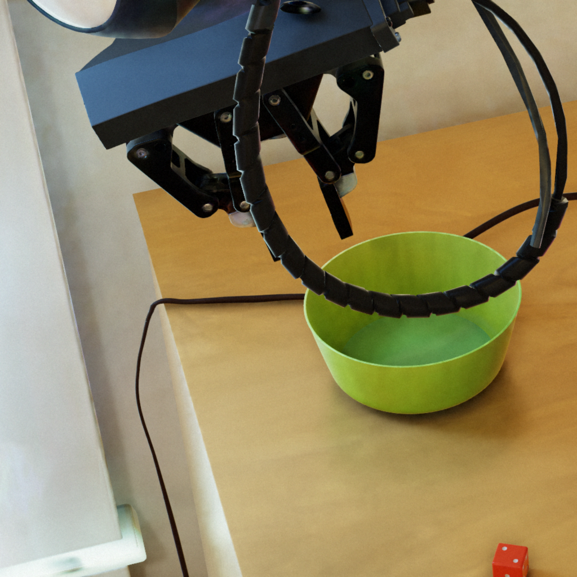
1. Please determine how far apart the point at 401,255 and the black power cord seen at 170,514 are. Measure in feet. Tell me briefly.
About 0.9 feet, straight-line.
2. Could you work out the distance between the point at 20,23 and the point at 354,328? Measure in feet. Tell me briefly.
The distance is about 0.9 feet.
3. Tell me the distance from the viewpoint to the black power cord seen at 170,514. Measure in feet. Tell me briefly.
I'd estimate 4.4 feet.
